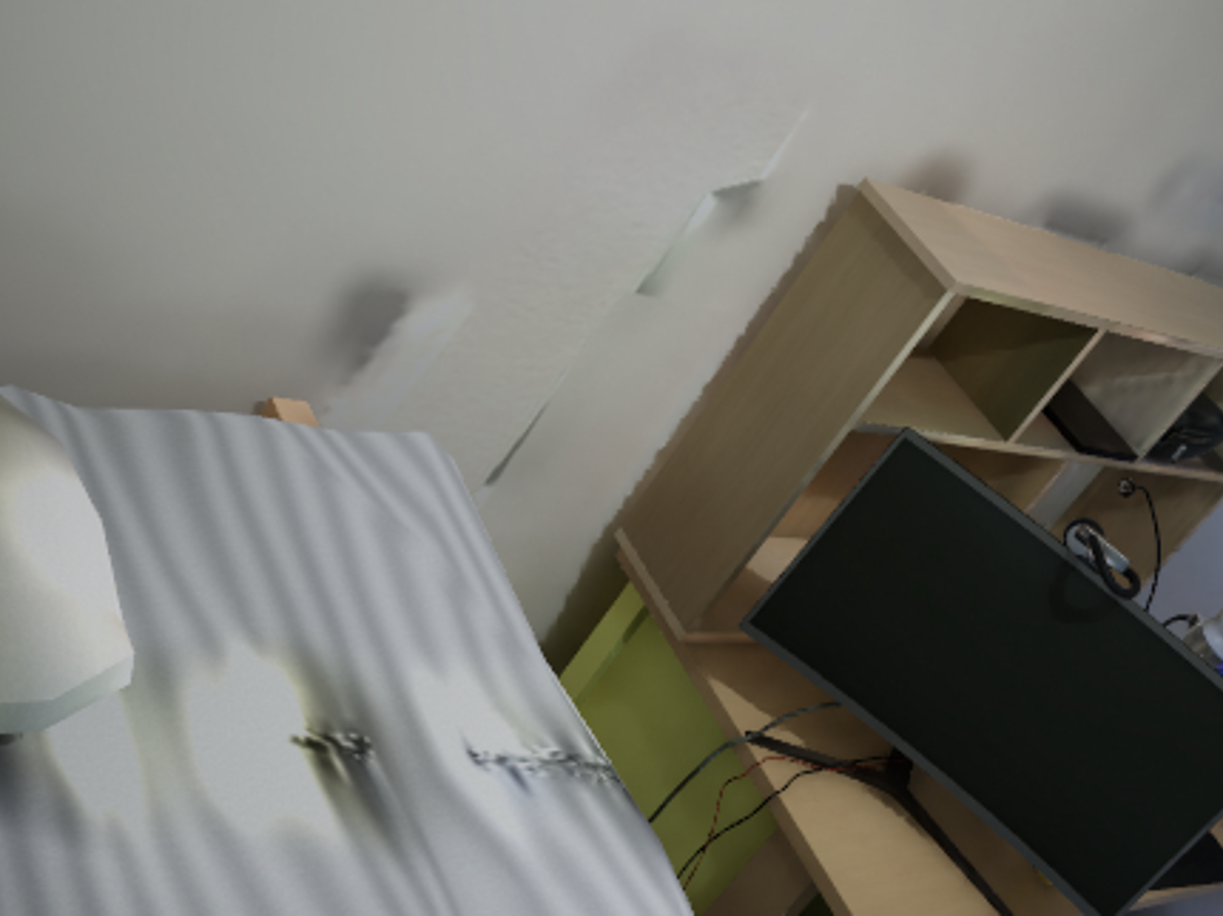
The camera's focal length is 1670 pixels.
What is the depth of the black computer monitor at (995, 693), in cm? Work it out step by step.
Actual size: about 71.4 cm
Opposite edges: (810, 538), (1185, 853)
Size in pixels = sqrt((1185 - 810)^2 + (853 - 538)^2) = 490 px
Distance = focal length * actual size / size in pixels = 1670 * 71.4 / 490 = 243.3 cm
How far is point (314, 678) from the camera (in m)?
1.636
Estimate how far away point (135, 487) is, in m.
1.731
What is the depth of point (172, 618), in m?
1.594
